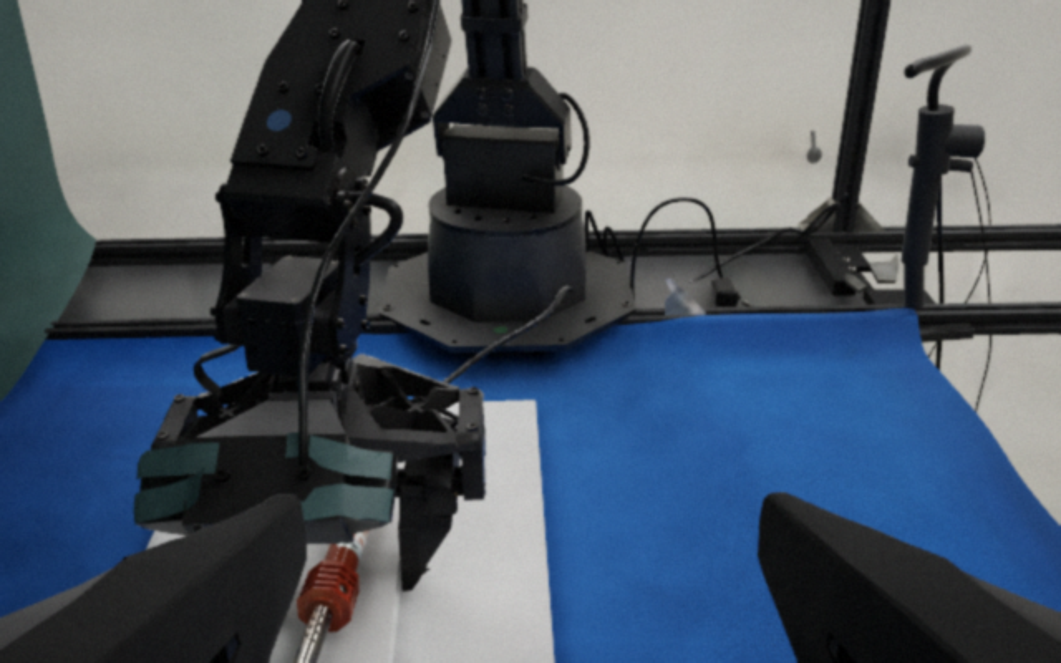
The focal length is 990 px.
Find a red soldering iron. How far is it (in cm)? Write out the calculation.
Position in the image: (322, 589)
Endpoints: (301, 587), (354, 603)
Apparent size = sqrt((354 - 301)^2 + (603 - 587)^2) = 55 px
Physical size ≈ 2.6 cm
Depth = focal length * physical size / apparent size = 990 * 2.6 / 55 = 46.8 cm
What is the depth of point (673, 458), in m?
0.65
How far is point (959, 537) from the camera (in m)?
0.58
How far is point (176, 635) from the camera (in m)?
0.10
